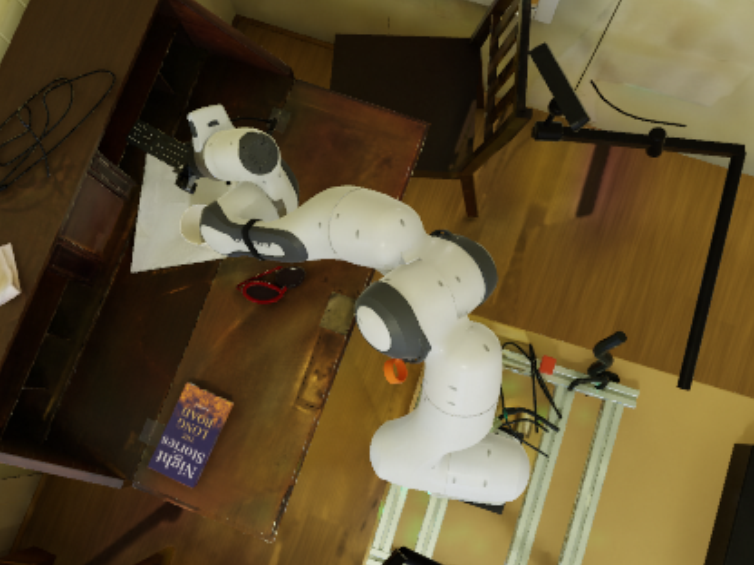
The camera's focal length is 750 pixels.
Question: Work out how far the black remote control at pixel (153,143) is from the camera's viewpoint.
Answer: 5.0 ft.

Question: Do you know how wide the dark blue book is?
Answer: 0.4 ft.

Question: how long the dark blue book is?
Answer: 0.6 ft.

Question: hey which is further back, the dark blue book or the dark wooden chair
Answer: The dark wooden chair.

